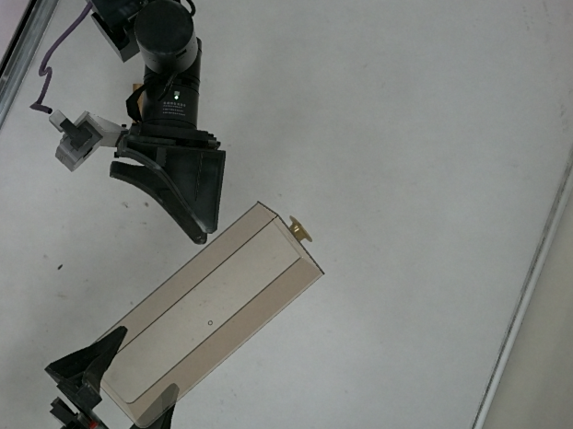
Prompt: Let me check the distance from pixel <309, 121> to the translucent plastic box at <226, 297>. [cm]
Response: 54

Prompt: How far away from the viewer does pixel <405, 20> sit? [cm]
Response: 167

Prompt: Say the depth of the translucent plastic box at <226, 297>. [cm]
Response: 115

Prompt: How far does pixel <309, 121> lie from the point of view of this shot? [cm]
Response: 164

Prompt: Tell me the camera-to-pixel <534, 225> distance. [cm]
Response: 164

